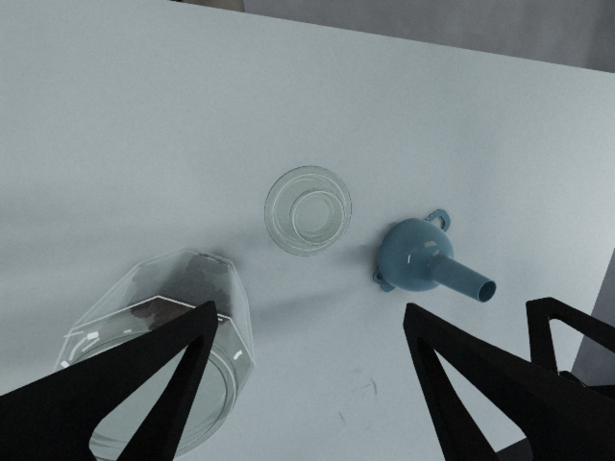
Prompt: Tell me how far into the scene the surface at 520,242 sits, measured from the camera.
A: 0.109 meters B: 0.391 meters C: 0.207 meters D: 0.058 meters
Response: B

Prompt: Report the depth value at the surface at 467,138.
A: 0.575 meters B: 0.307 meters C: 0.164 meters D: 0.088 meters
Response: B

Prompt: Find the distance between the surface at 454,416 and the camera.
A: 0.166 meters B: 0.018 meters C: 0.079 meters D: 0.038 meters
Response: C

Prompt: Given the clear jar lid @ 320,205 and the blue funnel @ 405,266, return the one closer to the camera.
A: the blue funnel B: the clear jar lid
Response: B

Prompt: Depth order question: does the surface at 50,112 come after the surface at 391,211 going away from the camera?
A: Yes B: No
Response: B

